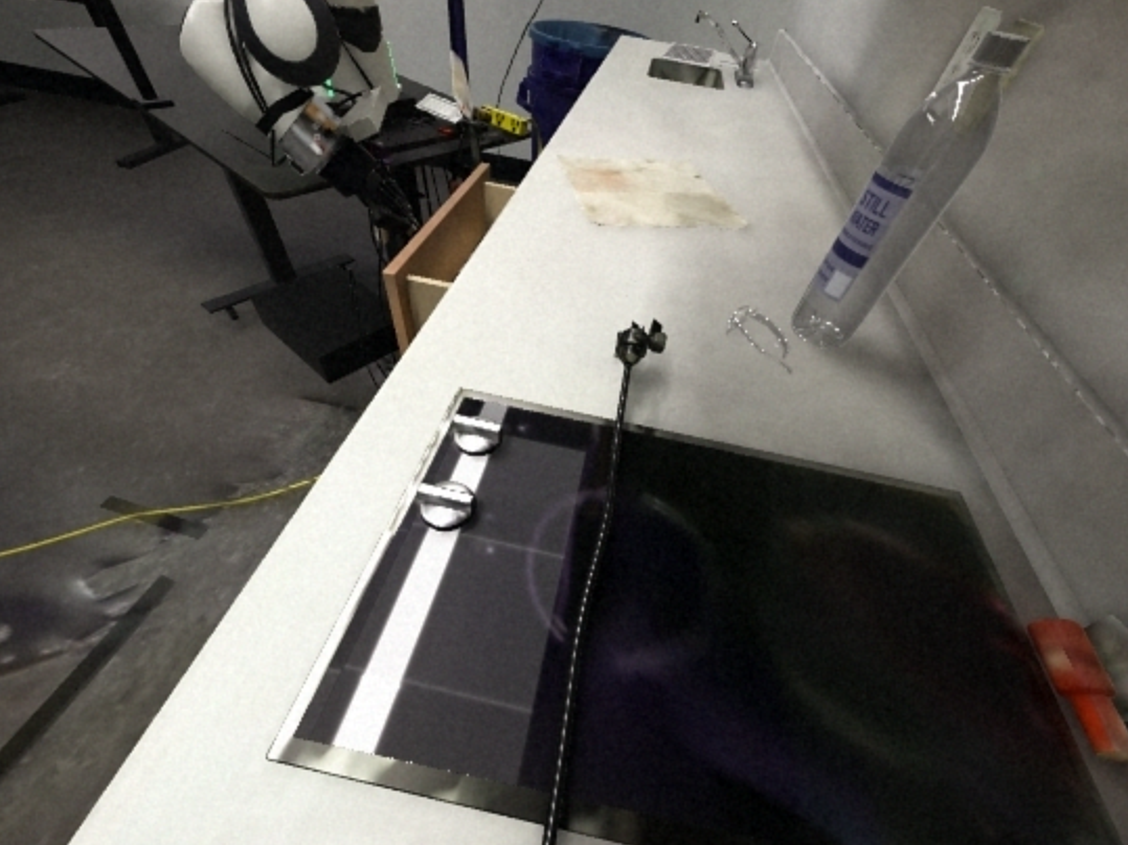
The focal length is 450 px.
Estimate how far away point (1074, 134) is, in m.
0.463
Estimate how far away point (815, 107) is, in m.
1.186
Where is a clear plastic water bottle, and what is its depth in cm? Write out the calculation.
Position in the image: (905, 191)
Endpoints: (870, 180), (933, 223)
Size in the image = sqrt((933 - 870)^2 + (223 - 180)^2) = 76 px
Physical size: about 7.3 cm
Depth = focal length * physical size / size in the image = 450 * 7.3 / 76 = 43.2 cm
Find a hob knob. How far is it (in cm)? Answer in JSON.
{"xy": [488, 431], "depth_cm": 38.6}
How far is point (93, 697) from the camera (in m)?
0.966
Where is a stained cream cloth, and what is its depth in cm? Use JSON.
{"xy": [666, 187], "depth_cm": 84.6}
